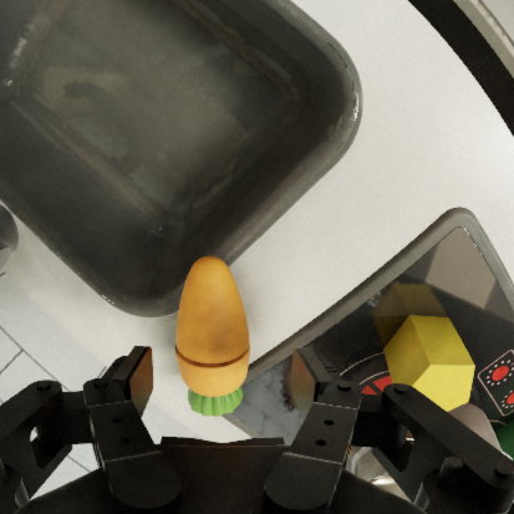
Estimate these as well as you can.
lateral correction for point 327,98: Right
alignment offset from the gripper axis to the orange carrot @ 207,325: 0.7 cm to the left, then 1.9 cm up
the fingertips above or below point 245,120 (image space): Below
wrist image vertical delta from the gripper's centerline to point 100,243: 5.1 cm up
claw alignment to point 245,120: 1.4 cm to the right, then 12.5 cm up
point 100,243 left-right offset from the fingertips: 7.5 cm to the left
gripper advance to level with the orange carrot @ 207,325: 0.5 cm
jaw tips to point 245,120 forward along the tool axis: 6.6 cm
